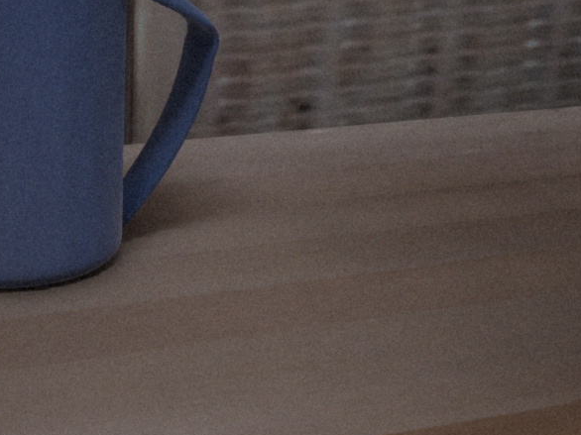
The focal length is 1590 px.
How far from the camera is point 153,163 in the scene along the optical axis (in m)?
0.538

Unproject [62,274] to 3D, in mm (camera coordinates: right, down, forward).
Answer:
(-71, 18, 498)

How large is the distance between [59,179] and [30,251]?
0.024 meters

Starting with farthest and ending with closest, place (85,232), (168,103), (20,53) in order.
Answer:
(168,103) > (85,232) > (20,53)

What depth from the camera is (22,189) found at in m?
0.481

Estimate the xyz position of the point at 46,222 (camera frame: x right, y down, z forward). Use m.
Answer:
(-0.075, 0.002, 0.488)

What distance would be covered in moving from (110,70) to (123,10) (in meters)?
0.020

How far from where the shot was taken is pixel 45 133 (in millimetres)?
478

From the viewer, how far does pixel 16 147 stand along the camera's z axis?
0.476 meters

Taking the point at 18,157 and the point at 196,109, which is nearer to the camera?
the point at 18,157

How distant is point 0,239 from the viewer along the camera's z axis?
1.591 ft

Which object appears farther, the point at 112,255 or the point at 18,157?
the point at 112,255

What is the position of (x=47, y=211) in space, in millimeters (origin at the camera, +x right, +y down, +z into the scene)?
(-75, -2, 487)

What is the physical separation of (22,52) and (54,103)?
19mm

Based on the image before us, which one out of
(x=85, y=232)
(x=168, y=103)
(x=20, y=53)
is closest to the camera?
(x=20, y=53)

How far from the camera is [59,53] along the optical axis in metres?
0.472

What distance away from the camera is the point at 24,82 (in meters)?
0.470

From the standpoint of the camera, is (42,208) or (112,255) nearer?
(42,208)

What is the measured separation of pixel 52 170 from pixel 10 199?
0.015m

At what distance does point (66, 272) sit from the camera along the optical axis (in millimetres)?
498

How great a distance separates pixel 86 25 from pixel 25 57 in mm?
22

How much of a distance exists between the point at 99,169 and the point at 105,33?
4.4 cm

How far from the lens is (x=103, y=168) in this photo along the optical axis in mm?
499
